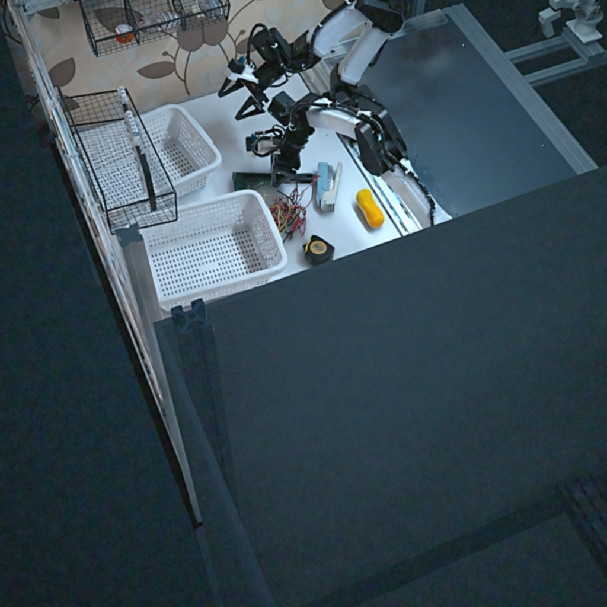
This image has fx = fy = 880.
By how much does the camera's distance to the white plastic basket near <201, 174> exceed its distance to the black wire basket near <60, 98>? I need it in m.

0.30

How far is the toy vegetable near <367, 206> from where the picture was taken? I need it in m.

2.25

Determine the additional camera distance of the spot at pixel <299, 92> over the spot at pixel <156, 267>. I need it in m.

0.36

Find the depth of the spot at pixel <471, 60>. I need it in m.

2.62

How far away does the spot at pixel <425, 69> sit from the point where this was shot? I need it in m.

2.60

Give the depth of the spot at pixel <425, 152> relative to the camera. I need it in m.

2.42

